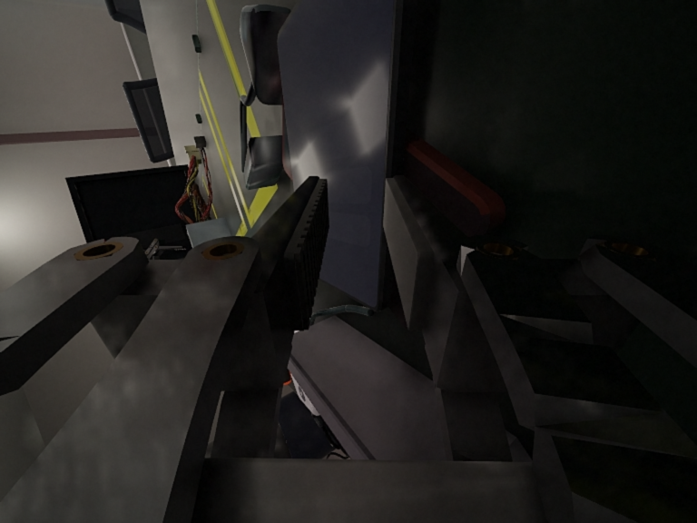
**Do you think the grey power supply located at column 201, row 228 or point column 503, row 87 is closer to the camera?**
point column 503, row 87

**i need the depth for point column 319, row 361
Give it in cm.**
around 19.3cm

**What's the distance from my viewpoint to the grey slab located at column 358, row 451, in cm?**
around 12.5cm

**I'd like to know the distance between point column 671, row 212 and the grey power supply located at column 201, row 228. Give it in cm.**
around 71.9cm

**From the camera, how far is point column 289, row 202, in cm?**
around 7.7cm

